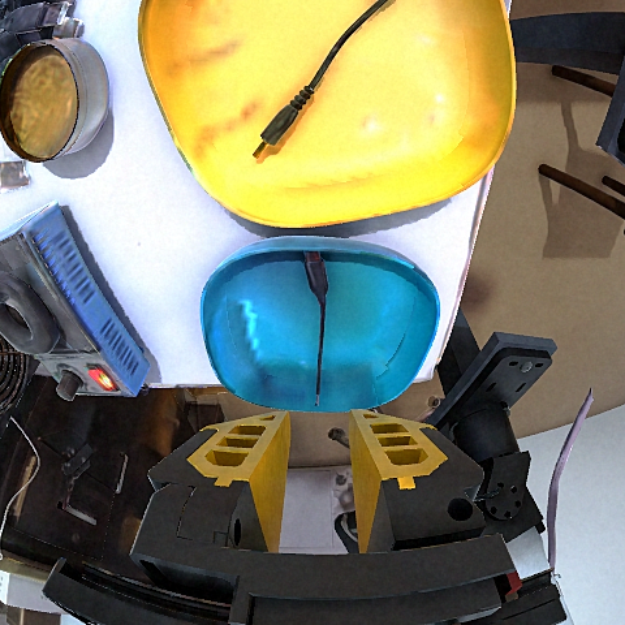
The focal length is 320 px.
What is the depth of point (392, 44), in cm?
10.3
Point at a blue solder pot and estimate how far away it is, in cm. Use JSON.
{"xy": [33, 313], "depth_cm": 13.2}
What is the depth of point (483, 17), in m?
0.079
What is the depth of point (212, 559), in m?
0.040
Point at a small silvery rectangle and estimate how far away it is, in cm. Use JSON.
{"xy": [7, 172], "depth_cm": 12.1}
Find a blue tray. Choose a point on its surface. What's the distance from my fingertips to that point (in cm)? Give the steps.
Where the fingertips would meet: at (320, 424), depth: about 12.7 cm
Blue tray: at (375, 320), depth: about 21.4 cm
Forward = object depth - fingertip depth = 21.4 - 12.7 = 8.7 cm
Right of the fingertips: about 3.6 cm
Down from the fingertips: about -4.1 cm
Straight-line distance = sqrt(forward^2 + right^2 + down^2) = sqrt(8.7^2 + 3.6^2 + (-4.1)^2) = 10.3 cm
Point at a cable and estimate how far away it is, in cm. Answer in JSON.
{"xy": [314, 261], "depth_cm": 17.3}
